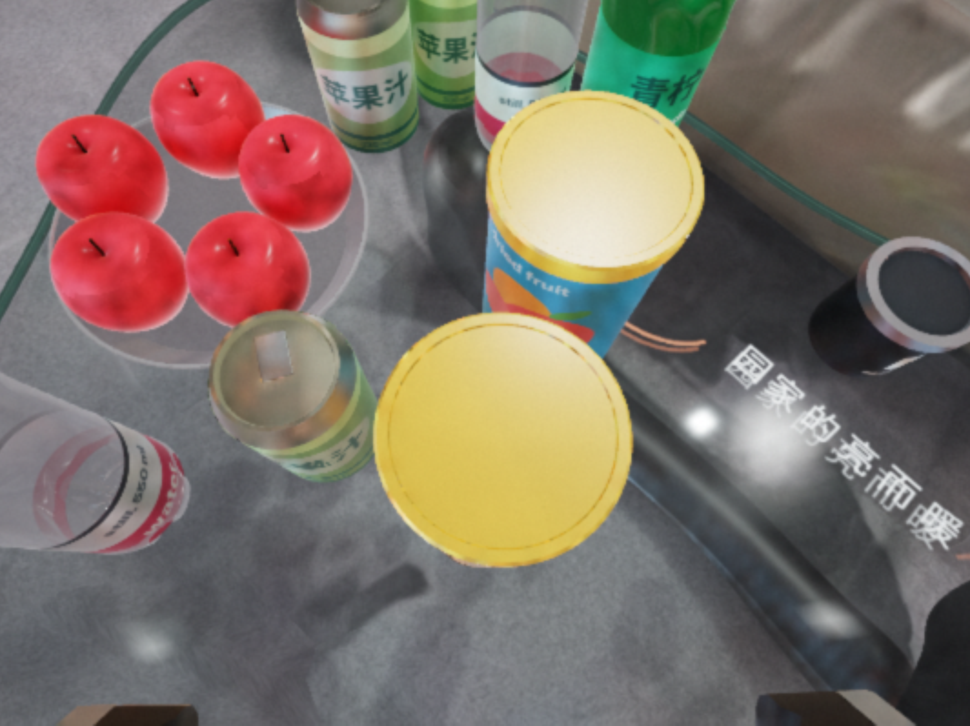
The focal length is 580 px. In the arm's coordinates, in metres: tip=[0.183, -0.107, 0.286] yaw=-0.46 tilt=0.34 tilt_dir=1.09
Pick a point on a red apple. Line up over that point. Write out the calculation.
Red apple: at (193, 111)
Going straight down, the gripper lands at: (468, 616)
Gap right in the picture ≈ -0.167 m
Gap up in the picture ≈ 0.290 m
Picture right, in the arm's axes = (cos(yaw), sin(yaw)) = (cos(-0.46), sin(-0.46)) = (0.896, -0.444)
Picture up, in the arm's axes = (-sin(yaw), cos(yaw)) = (0.444, 0.896)
Move = gap right × picture right + gap up × picture up = -0.167 × (0.896, -0.444) + 0.290 × (0.444, 0.896) = (-0.021, 0.334) m
New position = tip + move = (0.183, -0.107) + (-0.021, 0.334) = (0.162, 0.227) m
Length of the move = √((-0.021)² + 0.334²) = 0.335 m
Lined up to begin with (within 0.02 m)? 0.335 ≥ 0.02, so no
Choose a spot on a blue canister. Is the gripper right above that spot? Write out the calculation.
Blue canister: at (599, 248)
Going straight down, the gripper lands at: (468, 616)
Gap right in the picture ≈ 0.039 m
Gap up in the picture ≈ 0.117 m
Picture right, in the arm's axes = (cos(yaw), sin(yaw)) = (cos(-0.46), sin(-0.46)) = (0.896, -0.444)
Picture up, in the arm's axes = (-sin(yaw), cos(yaw)) = (0.444, 0.896)
Move = gap right × picture right + gap up × picture up = 0.039 × (0.896, -0.444) + 0.117 × (0.444, 0.896) = (0.087, 0.088) m
New position = tip + move = (0.183, -0.107) + (0.087, 0.088) = (0.270, -0.019) m
Length of the move = √(0.087² + 0.088²) = 0.124 m
Lined up (within 0.02 m)? 0.124 ≥ 0.02, so no
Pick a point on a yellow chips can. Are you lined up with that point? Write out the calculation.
Yellow chips can: at (517, 473)
Going straight down, the gripper lands at: (468, 616)
Gap right in the picture ≈ 0.011 m
Gap up in the picture ≈ 0.048 m
Picture right, in the arm's axes = (cos(yaw), sin(yaw)) = (cos(-0.46), sin(-0.46)) = (0.896, -0.444)
Picture up, in the arm's axes = (-sin(yaw), cos(yaw)) = (0.444, 0.896)
Move = gap right × picture right + gap up × picture up = 0.011 × (0.896, -0.444) + 0.048 × (0.444, 0.896) = (0.031, 0.038) m
New position = tip + move = (0.183, -0.107) + (0.031, 0.038) = (0.214, -0.069) m
Length of the move = √(0.031² + 0.038²) = 0.049 m
Lined up (within 0.02 m)? 0.049 ≥ 0.02, so no
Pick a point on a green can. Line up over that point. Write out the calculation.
Green can: at (293, 368)
Going straight down, the gripper lands at: (468, 616)
Gap right in the picture ≈ -0.077 m
Gap up in the picture ≈ 0.109 m
Picture right, in the arm's axes = (cos(yaw), sin(yaw)) = (cos(-0.46), sin(-0.46)) = (0.896, -0.444)
Picture up, in the arm's axes = (-sin(yaw), cos(yaw)) = (0.444, 0.896)
Move = gap right × picture right + gap up × picture up = -0.077 × (0.896, -0.444) + 0.109 × (0.444, 0.896) = (-0.021, 0.132) m
New position = tip + move = (0.183, -0.107) + (-0.021, 0.132) = (0.162, 0.025) m
Length of the move = √((-0.021)² + 0.132²) = 0.134 m
Lined up to begin with (within 0.02 m)? 0.134 ≥ 0.02, so no
